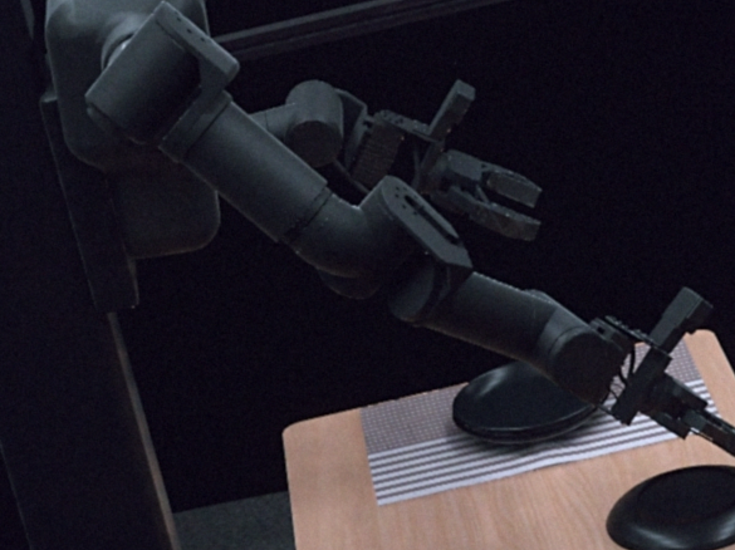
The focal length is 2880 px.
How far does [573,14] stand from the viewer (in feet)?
14.473

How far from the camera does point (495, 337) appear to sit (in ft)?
10.512

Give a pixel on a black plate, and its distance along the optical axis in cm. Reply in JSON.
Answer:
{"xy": [686, 506], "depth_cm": 340.6}

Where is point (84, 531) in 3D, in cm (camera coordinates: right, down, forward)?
(-33.8, 30.7, 344.1)

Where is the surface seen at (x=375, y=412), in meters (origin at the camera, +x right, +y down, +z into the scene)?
(0.010, 0.186, 3.893)

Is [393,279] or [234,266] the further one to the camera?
[234,266]

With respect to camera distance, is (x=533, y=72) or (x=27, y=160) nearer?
(x=27, y=160)

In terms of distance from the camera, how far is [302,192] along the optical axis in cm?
307.5

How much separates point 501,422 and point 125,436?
22.15 inches

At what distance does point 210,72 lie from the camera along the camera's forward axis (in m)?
3.046

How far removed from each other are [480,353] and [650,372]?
1282mm

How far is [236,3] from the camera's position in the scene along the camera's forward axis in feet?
14.496

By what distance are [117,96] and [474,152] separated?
1.507 m

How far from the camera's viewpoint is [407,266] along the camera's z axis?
3.171m

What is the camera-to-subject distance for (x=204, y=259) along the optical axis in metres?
4.581

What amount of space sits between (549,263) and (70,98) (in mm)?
1505

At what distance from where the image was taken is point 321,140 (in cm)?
367.7
